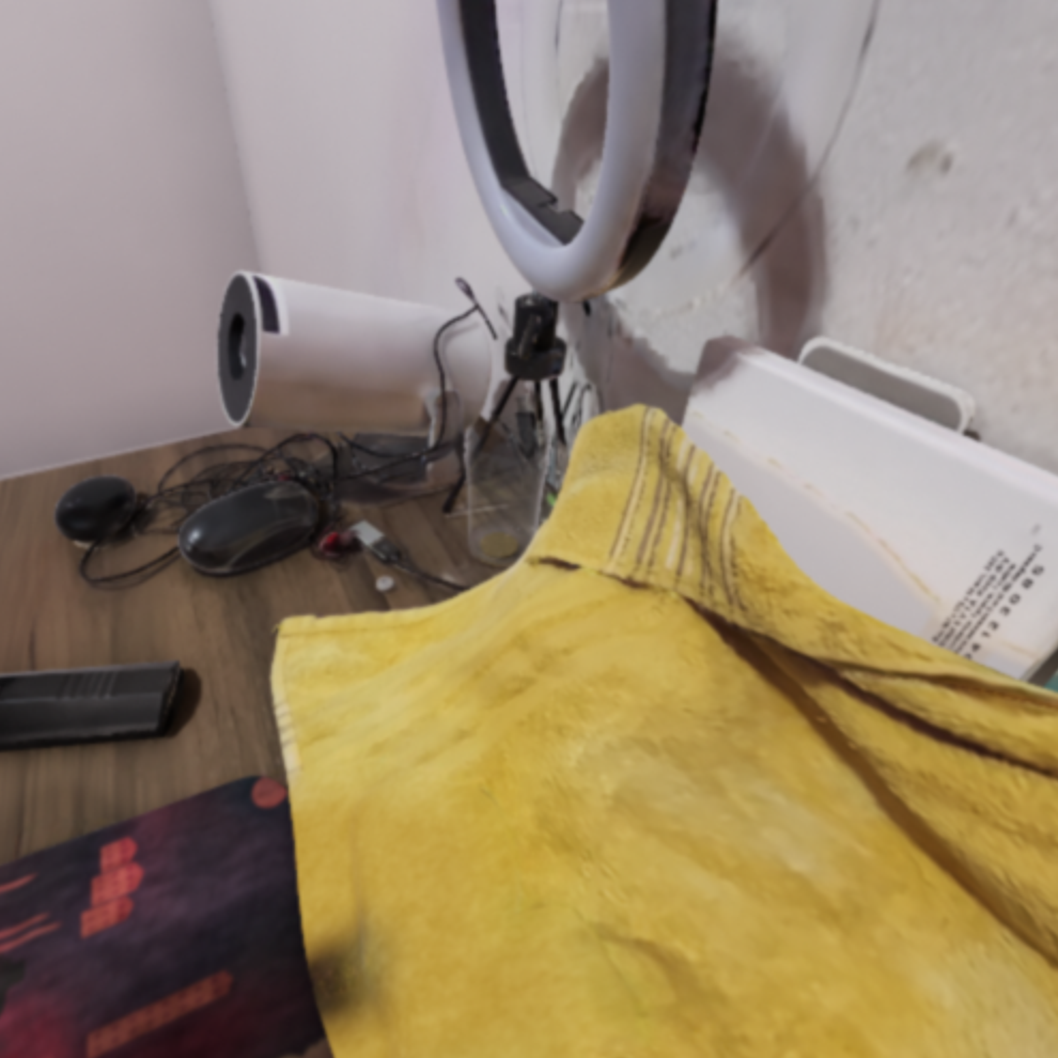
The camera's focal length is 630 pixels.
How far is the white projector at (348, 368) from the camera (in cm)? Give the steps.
Physical span ≈ 15.6 cm
Edges: (218, 344), (440, 386)
Apparent span = √((440 − 218)² + (386 − 344)²) = 226 px
Depth = focal length × physical span ÷ apparent span = 630 × 15.6 ÷ 226 = 43.5 cm
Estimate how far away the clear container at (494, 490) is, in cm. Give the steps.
Physical span ≈ 4.7 cm
Edges: (468, 490), (542, 490)
Apparent span = 542 − 468 = 74 px
Depth = focal length × physical span ÷ apparent span = 630 × 4.7 ÷ 74 = 40.0 cm
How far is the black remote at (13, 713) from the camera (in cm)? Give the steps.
Physical span ≈ 4.1 cm
Edges: (10, 673), (17, 750)
Apparent span = √((17 − 10)² + (750 − 673)²) = 77 px
Depth = focal length × physical span ÷ apparent span = 630 × 4.1 ÷ 77 = 33.5 cm
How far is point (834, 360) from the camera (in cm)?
25.4
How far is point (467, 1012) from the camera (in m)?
0.211
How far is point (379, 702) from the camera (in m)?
0.322
